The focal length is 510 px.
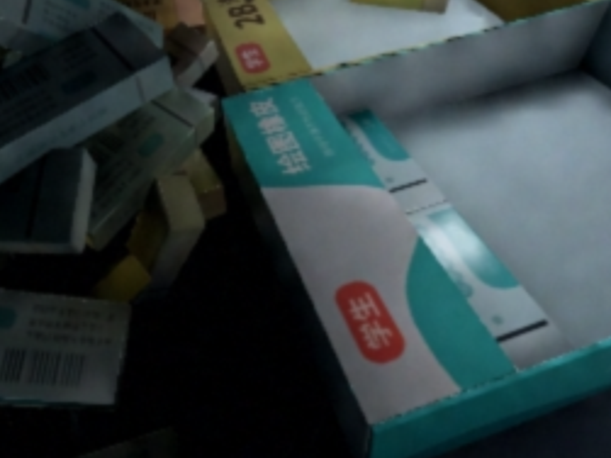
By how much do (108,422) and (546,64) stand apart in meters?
0.22

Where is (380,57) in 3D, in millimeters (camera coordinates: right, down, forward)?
(27, -67, 189)

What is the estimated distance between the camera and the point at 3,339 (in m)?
0.11

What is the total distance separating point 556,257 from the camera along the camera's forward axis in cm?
17.4

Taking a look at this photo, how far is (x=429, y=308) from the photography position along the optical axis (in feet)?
0.41

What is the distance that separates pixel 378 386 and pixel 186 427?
0.06 meters

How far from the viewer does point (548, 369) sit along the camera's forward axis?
11.9cm

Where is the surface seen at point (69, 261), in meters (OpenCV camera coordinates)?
(-0.068, 0.008, 0.138)

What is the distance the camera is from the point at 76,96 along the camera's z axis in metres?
0.11

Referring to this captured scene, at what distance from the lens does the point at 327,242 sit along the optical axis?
5.39 inches

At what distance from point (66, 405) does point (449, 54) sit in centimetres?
17.6

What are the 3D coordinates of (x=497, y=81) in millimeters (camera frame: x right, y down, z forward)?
(80, -66, 223)

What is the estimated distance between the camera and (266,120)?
16.7 centimetres

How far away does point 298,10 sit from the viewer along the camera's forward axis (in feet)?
0.90

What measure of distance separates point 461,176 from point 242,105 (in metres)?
0.08

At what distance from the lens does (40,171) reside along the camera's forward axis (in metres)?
0.11

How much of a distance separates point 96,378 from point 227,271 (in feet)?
0.22
